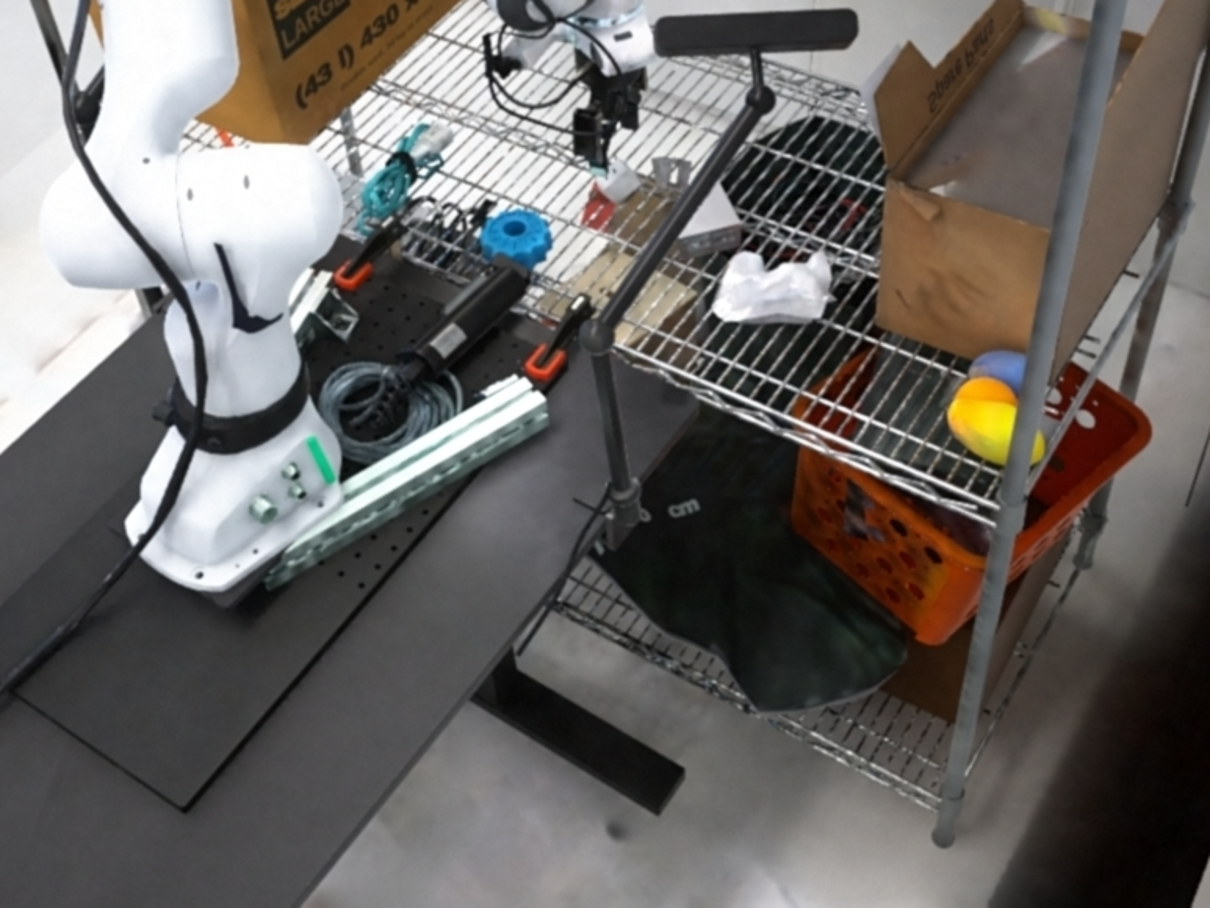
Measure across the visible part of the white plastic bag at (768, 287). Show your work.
Actual span ≈ 12.0 cm
Edge pixels: (718, 289), (829, 286)
Apparent span = √((829 - 718)² + (289 - 286)²) = 111 px
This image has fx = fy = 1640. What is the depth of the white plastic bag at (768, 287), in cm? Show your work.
Depth = focal length · actual span / apparent span = 1640 · 12.0 / 111 = 177.3 cm
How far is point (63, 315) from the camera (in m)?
2.962
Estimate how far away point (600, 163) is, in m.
1.884
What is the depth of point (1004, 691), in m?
2.236
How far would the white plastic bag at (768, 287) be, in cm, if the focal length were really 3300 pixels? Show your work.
Depth = focal length · actual span / apparent span = 3300 · 12.0 / 111 = 356.8 cm
